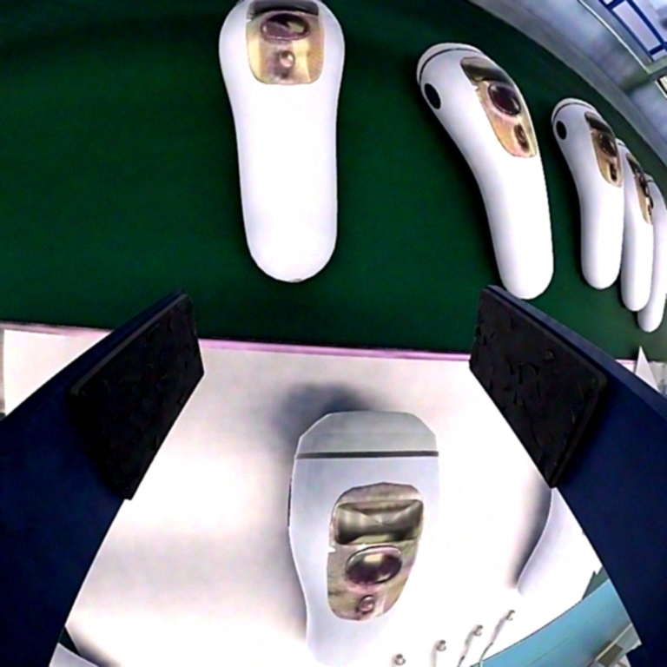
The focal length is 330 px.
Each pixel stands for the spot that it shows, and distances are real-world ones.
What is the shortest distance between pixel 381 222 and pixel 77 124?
0.201 m

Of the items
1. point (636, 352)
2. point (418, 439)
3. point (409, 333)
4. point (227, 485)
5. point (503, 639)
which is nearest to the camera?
point (418, 439)

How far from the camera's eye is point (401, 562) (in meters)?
0.115

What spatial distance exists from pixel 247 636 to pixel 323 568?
0.394 feet

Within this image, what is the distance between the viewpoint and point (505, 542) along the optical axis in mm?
208

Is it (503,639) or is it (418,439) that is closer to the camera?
(418,439)

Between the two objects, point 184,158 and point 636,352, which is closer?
point 184,158

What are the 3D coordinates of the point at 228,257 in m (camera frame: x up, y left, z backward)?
(0.039, 0.053, -0.161)

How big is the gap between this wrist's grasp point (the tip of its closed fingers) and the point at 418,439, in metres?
0.068

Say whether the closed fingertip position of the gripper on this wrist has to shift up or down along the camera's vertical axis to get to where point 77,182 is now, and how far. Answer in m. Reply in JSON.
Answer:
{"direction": "up", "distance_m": 0.084}

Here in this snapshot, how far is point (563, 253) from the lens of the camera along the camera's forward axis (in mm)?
234

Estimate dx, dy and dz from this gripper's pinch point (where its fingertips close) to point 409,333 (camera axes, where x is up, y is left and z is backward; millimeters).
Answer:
(0, -43, -97)

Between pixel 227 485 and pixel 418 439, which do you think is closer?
pixel 418 439

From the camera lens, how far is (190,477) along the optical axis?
147 mm

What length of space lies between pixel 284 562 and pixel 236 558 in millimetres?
28

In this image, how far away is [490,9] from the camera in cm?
23.2

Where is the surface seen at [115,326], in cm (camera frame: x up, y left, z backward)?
(0.3, 11.0, -14.4)

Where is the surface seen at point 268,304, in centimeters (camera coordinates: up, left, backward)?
(1.5, 3.3, -16.7)

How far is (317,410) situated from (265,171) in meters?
0.115

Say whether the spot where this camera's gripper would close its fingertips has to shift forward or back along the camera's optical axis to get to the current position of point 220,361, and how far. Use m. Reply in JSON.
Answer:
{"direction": "forward", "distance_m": 0.061}

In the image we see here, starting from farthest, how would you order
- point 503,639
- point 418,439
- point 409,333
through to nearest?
1. point 503,639
2. point 409,333
3. point 418,439

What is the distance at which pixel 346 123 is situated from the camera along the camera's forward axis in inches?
7.11

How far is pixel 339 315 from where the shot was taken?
177 millimetres

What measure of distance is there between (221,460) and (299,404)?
0.049 meters

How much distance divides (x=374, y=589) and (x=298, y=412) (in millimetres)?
93

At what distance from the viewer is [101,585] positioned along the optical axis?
12.8 cm

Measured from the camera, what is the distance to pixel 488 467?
197 millimetres
